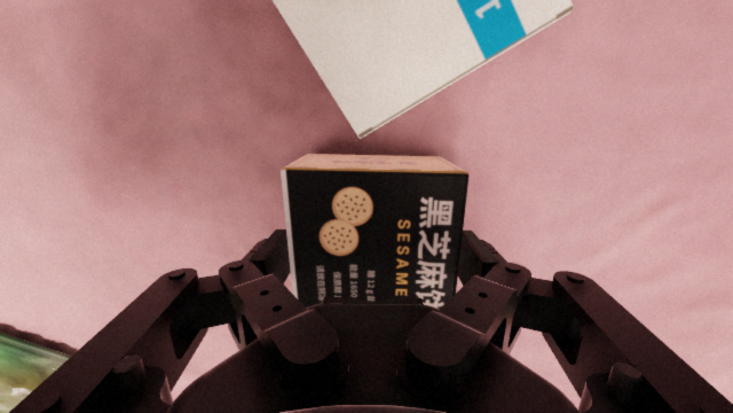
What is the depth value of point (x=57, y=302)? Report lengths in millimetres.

Approximately 207 mm

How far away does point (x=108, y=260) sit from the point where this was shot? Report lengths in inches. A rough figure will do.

Approximately 8 in

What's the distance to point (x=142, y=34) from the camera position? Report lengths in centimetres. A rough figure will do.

Approximately 15 cm

